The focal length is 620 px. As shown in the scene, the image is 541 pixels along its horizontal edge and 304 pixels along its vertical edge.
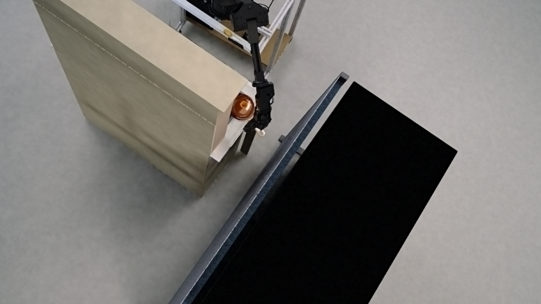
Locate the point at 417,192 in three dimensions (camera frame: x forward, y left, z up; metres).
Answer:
(1.780, -0.425, -0.118)

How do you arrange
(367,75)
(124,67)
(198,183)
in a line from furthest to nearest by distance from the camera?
(367,75) > (198,183) > (124,67)

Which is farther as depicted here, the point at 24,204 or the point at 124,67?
the point at 24,204

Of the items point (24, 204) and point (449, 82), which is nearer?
point (24, 204)

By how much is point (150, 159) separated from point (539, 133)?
5.926 ft

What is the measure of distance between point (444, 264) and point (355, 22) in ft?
3.896

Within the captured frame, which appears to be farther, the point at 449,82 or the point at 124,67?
the point at 449,82

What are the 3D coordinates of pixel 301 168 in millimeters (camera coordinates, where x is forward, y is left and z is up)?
(1750, -89, -47)

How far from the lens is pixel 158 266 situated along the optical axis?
8.176 feet

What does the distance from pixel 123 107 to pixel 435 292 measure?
151.6 centimetres

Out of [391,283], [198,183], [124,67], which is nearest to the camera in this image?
[124,67]

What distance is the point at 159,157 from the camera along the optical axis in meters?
2.400

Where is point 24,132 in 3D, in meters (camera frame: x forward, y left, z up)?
(2.564, 1.025, 0.083)

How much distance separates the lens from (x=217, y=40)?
110.32 inches

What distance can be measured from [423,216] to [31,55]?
1.845 m

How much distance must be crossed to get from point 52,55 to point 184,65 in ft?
4.425

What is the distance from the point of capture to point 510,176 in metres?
2.825

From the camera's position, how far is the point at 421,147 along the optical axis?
1.821 meters

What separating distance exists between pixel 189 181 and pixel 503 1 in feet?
6.031

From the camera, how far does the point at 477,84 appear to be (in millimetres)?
2931

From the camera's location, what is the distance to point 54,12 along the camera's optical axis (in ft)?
5.458

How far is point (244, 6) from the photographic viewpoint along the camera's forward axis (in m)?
1.669

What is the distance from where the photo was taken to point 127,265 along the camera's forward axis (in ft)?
8.123
